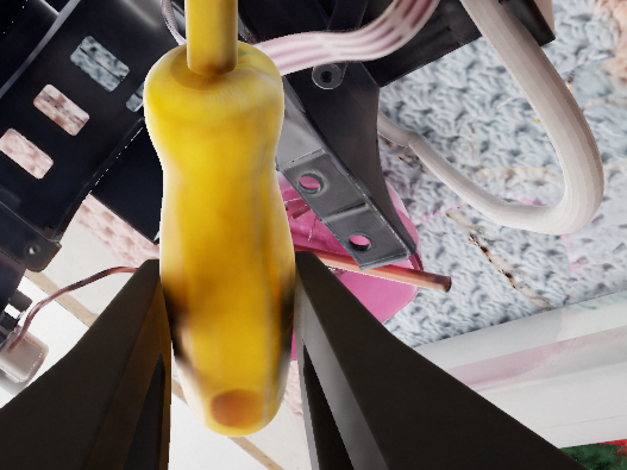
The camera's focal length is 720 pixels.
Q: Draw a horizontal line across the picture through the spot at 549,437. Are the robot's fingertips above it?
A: Yes.
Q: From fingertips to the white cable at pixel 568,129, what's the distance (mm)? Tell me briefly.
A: Roughly 76 millimetres.
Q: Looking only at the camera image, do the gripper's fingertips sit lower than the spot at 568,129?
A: Yes.
